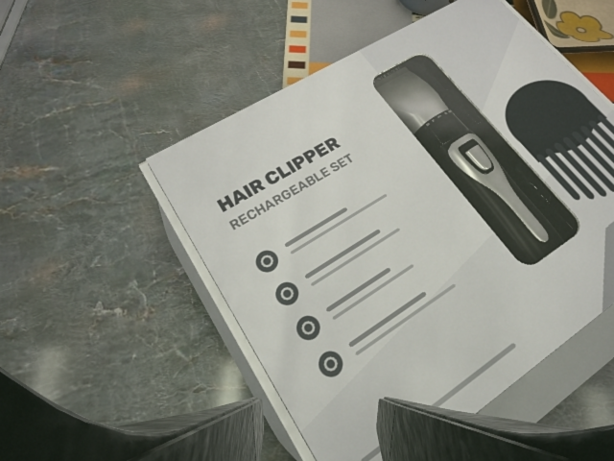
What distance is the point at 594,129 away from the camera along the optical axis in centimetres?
21.9

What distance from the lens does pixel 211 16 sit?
0.323 meters

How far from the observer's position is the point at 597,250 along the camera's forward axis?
0.642 feet

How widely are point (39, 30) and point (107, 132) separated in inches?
4.94

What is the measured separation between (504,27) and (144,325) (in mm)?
312

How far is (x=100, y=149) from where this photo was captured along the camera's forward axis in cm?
27.9

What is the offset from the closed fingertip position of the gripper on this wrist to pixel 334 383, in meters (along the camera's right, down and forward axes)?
(0.010, 0.030, 0.073)

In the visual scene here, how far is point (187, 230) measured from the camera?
0.193 m

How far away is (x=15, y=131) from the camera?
11.09 inches

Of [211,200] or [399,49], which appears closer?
[211,200]

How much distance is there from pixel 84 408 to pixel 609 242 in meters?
0.321

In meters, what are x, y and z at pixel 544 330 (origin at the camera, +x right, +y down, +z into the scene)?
(0.119, 0.050, 0.182)

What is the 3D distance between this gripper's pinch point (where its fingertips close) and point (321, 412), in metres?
0.081

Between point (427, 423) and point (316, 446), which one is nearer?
point (427, 423)

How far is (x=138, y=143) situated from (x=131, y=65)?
7.6cm

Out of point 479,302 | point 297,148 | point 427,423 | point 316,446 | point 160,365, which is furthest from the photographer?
point 160,365

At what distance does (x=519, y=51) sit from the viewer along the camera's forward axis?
0.776 feet

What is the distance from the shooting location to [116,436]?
1.19 inches

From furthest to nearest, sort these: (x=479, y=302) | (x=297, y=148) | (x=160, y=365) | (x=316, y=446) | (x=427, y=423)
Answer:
(x=160, y=365) > (x=297, y=148) > (x=479, y=302) > (x=316, y=446) > (x=427, y=423)

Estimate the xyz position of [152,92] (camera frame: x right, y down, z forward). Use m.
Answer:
(-0.127, -0.113, 0.296)

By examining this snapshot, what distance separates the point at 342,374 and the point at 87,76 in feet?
1.007

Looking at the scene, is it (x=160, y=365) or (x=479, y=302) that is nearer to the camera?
(x=479, y=302)

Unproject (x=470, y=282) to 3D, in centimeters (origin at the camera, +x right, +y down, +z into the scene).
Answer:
(8.5, 2.7, 18.8)

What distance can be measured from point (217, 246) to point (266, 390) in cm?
7.6

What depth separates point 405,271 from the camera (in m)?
0.189

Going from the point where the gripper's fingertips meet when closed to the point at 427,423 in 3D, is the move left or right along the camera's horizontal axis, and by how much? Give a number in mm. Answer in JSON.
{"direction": "right", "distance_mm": 18}

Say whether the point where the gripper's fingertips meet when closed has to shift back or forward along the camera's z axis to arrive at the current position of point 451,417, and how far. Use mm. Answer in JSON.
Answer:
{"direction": "back", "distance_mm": 42}
